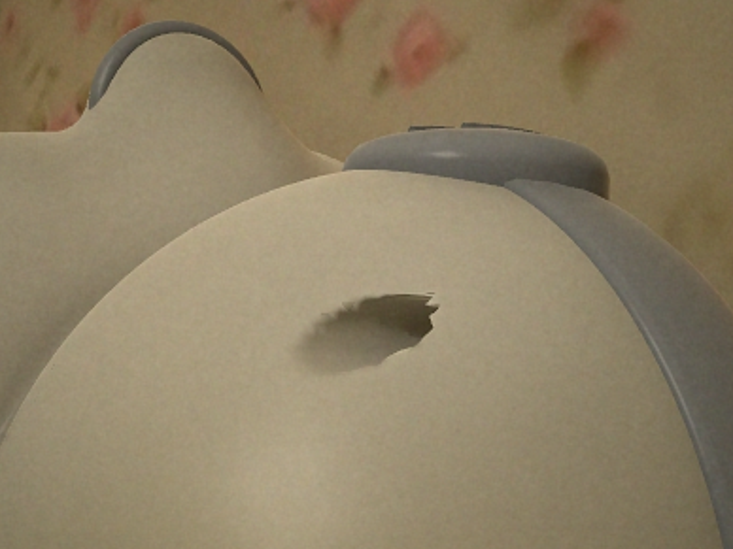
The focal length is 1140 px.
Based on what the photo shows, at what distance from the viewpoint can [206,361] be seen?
88 millimetres

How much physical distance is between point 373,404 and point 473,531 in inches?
0.45

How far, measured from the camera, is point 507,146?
0.346ft

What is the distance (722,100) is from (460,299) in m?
0.071

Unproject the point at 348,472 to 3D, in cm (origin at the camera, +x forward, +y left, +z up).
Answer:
(8.0, 0.1, -1.4)

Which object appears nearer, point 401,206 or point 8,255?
point 401,206

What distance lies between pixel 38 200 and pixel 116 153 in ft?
0.049

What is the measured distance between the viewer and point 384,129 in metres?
0.193

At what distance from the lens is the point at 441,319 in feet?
0.285

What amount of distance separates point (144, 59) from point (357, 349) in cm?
8.4

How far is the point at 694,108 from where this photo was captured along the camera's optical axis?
0.482ft

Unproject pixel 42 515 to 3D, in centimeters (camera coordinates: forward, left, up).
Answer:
(9.0, 2.6, -1.9)

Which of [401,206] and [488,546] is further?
[401,206]

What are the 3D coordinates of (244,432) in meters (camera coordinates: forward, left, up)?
(0.083, 0.009, -0.012)

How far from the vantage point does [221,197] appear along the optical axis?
14.3cm

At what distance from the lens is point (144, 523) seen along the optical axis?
3.27 inches

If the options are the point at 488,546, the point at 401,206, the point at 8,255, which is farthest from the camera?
the point at 8,255

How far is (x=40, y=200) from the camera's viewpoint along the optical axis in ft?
0.445

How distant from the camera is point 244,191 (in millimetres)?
145

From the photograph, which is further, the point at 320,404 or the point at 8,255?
the point at 8,255

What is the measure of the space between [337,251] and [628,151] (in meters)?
0.073

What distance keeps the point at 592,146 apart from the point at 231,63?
0.053m

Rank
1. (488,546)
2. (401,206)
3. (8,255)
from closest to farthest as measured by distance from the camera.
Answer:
(488,546) → (401,206) → (8,255)
